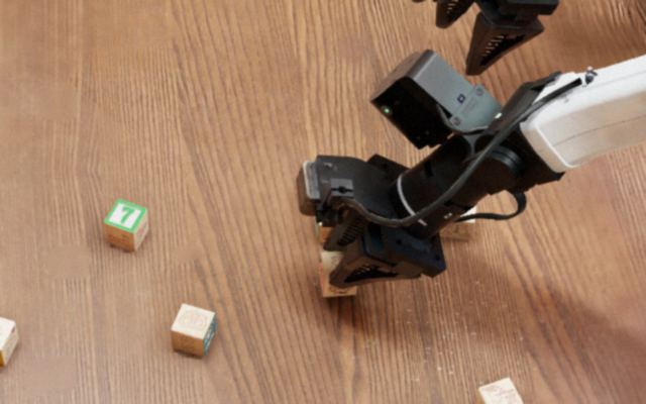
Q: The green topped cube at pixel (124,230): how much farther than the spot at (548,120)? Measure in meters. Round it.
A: 0.3 meters
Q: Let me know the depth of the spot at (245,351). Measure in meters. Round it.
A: 1.5 meters
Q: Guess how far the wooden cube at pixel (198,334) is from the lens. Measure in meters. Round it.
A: 1.5 meters
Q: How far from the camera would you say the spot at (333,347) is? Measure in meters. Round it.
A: 1.5 meters
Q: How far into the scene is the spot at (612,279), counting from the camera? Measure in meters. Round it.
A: 1.6 meters
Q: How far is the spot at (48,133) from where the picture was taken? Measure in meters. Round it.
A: 1.7 meters
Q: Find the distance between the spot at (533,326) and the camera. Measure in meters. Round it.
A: 1.6 meters
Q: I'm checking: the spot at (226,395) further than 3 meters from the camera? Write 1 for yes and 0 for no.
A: 0
